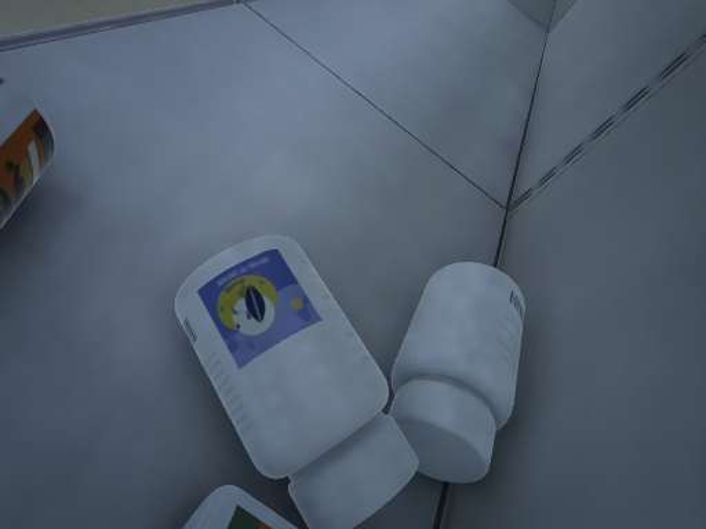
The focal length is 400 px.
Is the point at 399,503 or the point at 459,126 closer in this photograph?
the point at 399,503

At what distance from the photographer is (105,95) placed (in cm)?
20.1

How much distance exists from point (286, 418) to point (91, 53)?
0.722ft

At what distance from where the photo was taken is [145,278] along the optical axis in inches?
6.22

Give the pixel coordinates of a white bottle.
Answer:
(487, 302)

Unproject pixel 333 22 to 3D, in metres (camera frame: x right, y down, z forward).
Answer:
(-0.019, -0.234, 0.389)

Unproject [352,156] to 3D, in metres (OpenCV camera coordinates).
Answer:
(0.000, -0.074, 0.275)

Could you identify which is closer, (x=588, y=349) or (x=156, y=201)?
(x=588, y=349)

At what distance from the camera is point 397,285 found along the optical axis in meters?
0.224

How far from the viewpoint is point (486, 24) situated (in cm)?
71.1

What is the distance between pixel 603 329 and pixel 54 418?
0.186 metres

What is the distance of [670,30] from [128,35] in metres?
0.365

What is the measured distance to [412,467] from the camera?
0.119 meters

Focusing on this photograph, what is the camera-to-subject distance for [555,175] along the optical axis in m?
0.298

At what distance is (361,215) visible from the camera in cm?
24.4

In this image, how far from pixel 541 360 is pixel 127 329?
0.537 feet

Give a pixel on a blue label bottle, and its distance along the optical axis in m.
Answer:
(275, 339), 0.117 m

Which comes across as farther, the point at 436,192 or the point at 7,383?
the point at 436,192

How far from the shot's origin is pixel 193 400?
14.2 centimetres
